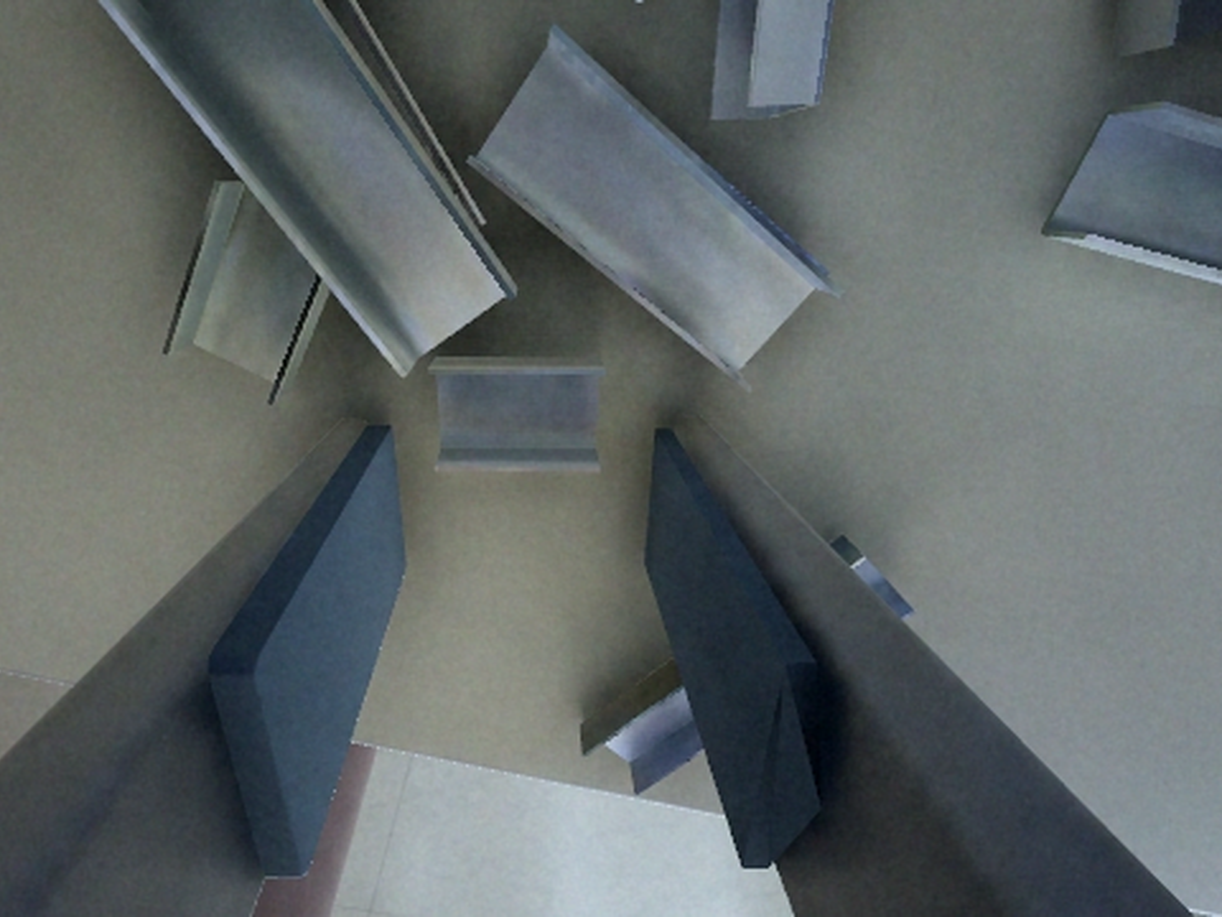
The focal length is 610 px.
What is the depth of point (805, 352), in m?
0.073
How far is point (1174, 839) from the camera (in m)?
0.111
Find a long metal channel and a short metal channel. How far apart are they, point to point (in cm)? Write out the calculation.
Long metal channel: at (400, 255), depth ≈ 5.6 cm
Short metal channel: at (507, 403), depth ≈ 7.5 cm
Gap across the image ≈ 1.5 cm
Depth gap = 7.5 - 5.6 = 1.9 cm
Distance = √(gap across the image² + depth gap²) = √(1.5² + 1.9²) = 2.4 cm
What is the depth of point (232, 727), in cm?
4.0
